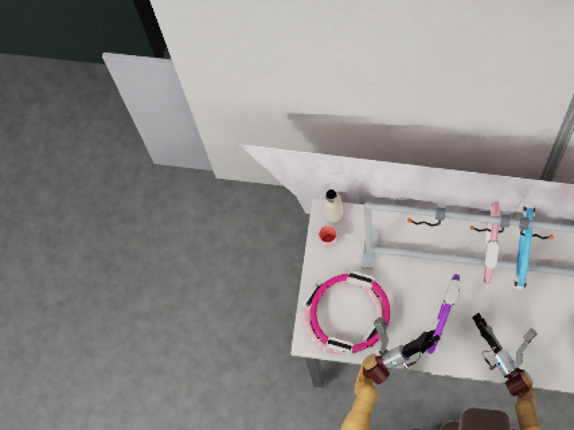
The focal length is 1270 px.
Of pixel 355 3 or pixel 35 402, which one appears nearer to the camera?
pixel 355 3

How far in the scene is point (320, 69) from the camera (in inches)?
167.33

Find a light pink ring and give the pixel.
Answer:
(316,286)

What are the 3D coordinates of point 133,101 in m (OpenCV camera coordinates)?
(-0.587, -0.435, 4.868)

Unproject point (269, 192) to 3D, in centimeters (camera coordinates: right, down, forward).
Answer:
(-7.5, -9.5, 544.0)

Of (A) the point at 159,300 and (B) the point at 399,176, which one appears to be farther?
(A) the point at 159,300

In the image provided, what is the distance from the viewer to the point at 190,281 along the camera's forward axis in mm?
5339

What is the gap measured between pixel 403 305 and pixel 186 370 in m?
1.145

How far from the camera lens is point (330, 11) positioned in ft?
12.626

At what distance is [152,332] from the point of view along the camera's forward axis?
17.323ft

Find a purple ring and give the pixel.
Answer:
[445, 307]

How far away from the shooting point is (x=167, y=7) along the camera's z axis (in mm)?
3990

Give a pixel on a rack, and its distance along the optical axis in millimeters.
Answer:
(370, 257), 4543 millimeters

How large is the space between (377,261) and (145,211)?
51.51 inches

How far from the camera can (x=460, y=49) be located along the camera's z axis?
3.953m

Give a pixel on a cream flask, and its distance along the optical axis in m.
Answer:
(332, 207), 4.452 m

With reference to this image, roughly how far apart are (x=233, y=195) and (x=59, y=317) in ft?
2.933

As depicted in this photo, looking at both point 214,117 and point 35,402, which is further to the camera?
point 35,402

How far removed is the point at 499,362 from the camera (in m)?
4.276

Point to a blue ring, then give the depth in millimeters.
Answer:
(523, 260), 4120 millimeters

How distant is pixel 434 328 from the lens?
4318 mm

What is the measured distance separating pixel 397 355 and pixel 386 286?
39.8 centimetres
